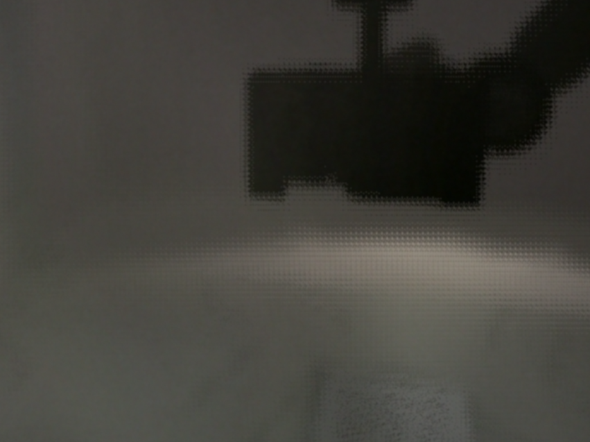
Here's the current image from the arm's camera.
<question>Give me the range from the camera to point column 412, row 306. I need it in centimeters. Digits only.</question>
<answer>22.1</answer>
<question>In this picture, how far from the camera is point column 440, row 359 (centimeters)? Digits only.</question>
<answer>22.5</answer>
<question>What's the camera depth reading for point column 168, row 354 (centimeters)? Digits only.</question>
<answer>23.4</answer>
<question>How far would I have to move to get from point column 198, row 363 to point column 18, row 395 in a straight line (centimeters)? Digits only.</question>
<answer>6.0</answer>
